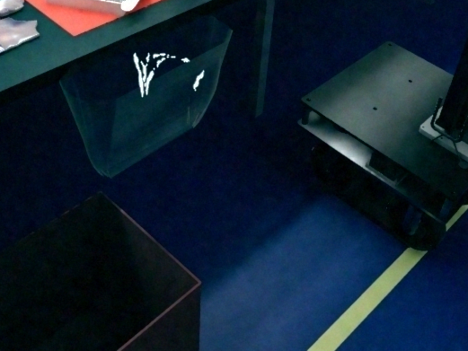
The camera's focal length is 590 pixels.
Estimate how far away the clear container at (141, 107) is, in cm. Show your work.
True span ≈ 33.6 cm
Edge pixels: (78, 128), (222, 62)
Span in pixels = √((222 - 78)² + (128 - 62)²) = 158 px
Distance = focal length · true span / span in pixels = 590 · 33.6 / 158 = 125.5 cm
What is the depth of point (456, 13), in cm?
301.5
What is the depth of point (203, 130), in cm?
212.4
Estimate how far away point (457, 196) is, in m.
1.507
